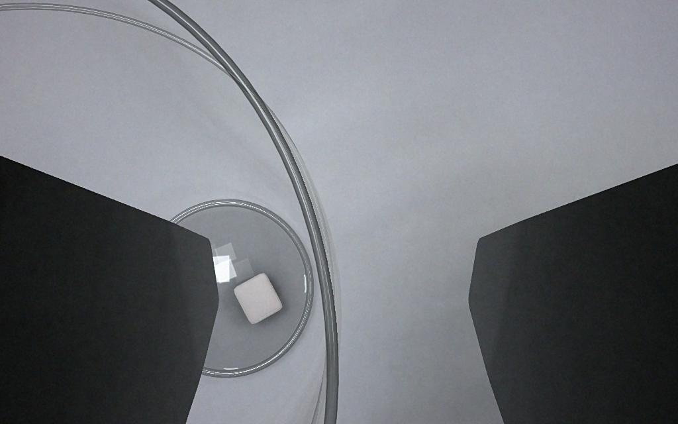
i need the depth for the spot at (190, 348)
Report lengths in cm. 6.8
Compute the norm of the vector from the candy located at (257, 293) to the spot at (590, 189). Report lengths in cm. 12.7
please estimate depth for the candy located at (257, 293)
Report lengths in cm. 20.2
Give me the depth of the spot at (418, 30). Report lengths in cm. 22.0
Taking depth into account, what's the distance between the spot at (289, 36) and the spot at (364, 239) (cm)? 8.2
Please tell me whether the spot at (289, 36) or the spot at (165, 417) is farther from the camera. spot at (289, 36)
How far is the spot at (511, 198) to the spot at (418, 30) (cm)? 7.3
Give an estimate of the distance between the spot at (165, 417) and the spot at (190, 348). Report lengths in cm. 1.0
